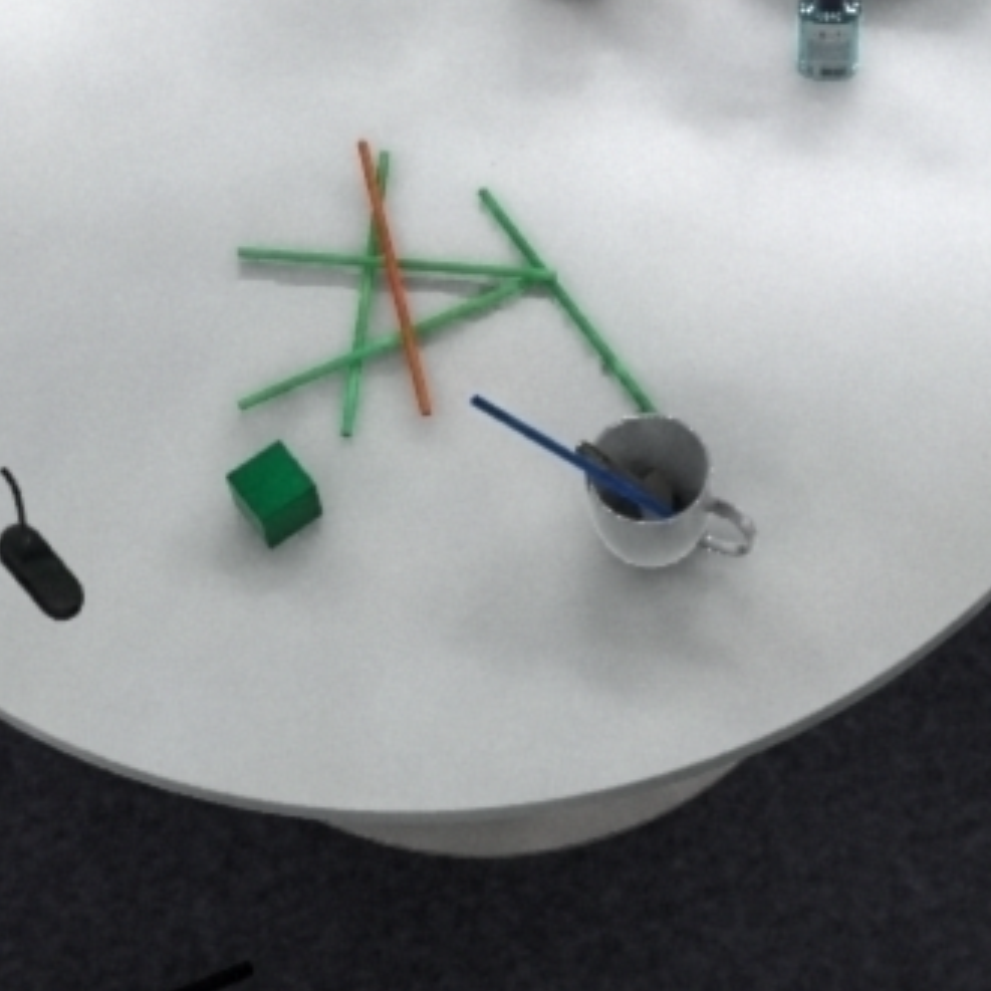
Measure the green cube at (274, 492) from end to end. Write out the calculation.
Actual size ≈ 6.6 cm
Endpoints: (250, 459), (300, 529)
Size in pixels = √((300 - 250)² + (529 - 459)²) = 86 px
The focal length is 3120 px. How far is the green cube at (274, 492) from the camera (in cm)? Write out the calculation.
Distance from the camera = focal length · actual size / size in pixels = 3120 · 6.6 / 86 = 239.4 cm
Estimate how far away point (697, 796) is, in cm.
295.9
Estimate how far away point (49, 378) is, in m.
2.404
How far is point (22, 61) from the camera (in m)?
2.550
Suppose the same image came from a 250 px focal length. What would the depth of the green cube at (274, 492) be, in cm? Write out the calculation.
Distance from the camera = focal length · actual size / size in pixels = 250 · 6.6 / 86 = 19.2 cm
